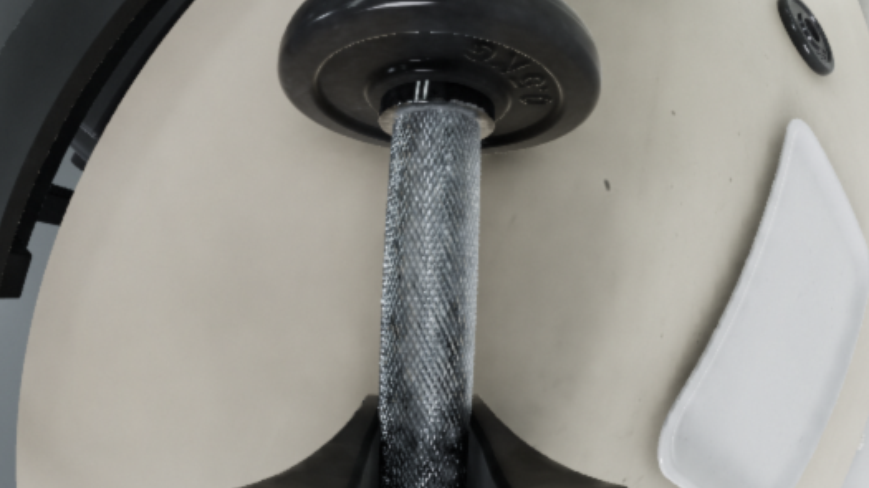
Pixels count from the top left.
So is the white tray at (x=750, y=440) left of the fingers, or right of them?
Options: right | left
right
wrist camera: gripper needs up or down to point at the white tray at (x=750, y=440)?
Options: down | up
down
